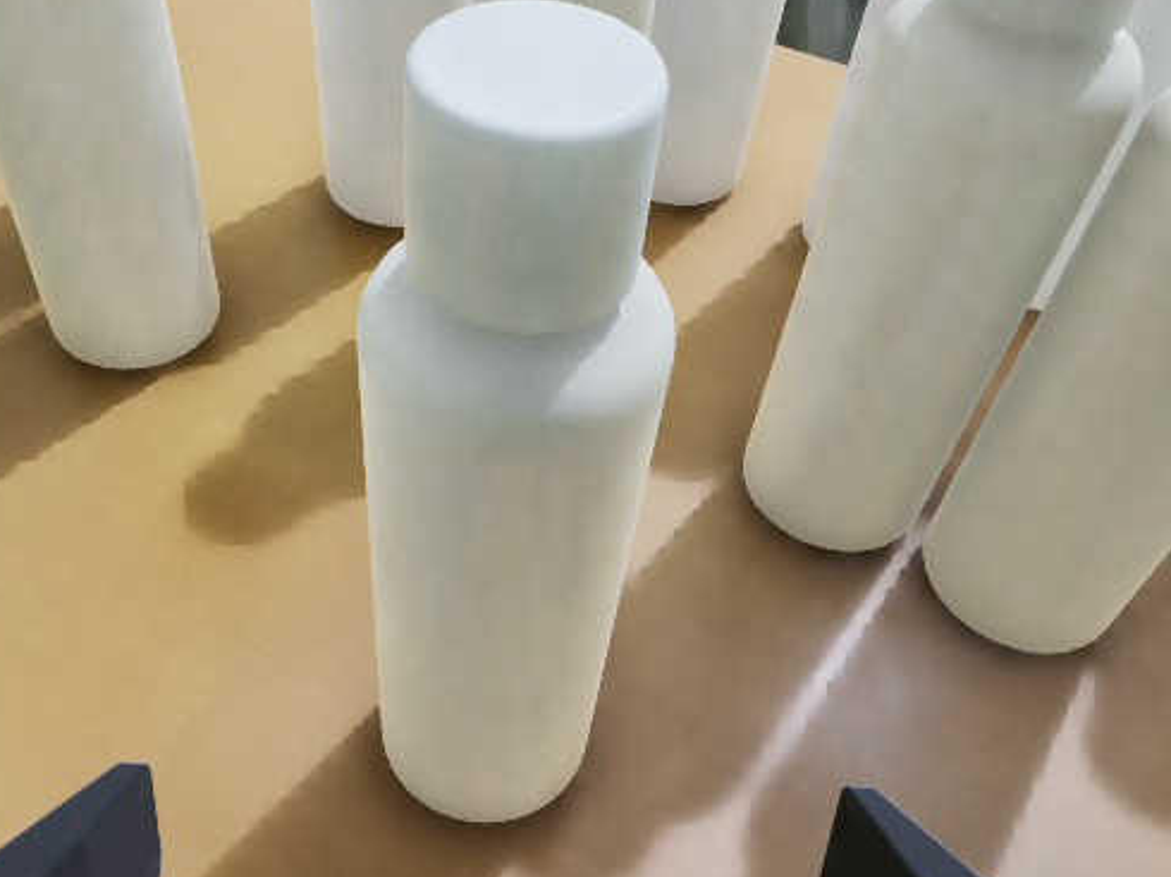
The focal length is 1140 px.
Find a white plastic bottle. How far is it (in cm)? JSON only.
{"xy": [486, 457], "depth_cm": 12.1}
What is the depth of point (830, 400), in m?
0.206
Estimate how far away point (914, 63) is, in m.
0.163
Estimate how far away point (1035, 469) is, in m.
0.191
